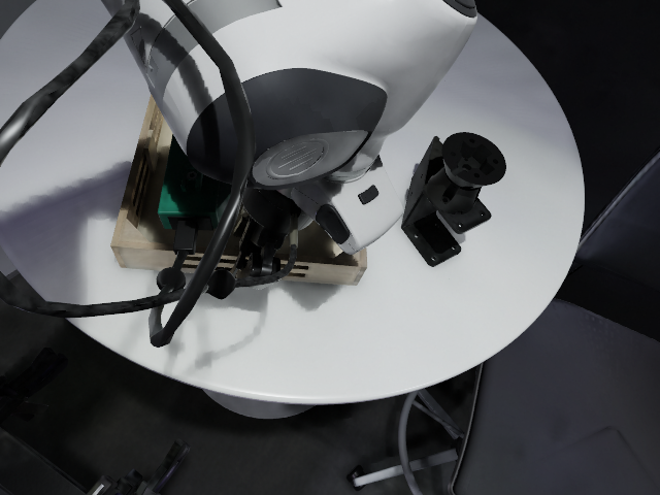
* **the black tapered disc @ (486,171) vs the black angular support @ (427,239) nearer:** black tapered disc
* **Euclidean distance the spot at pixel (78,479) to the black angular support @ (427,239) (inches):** 50.7
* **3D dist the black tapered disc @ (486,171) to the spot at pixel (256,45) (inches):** 14.8
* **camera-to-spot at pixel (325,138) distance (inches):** 8.9
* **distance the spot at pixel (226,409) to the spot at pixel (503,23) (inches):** 54.8
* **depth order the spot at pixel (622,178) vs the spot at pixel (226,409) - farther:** spot at pixel (226,409)
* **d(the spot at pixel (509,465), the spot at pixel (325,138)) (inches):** 29.5
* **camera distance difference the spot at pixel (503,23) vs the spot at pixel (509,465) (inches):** 17.3
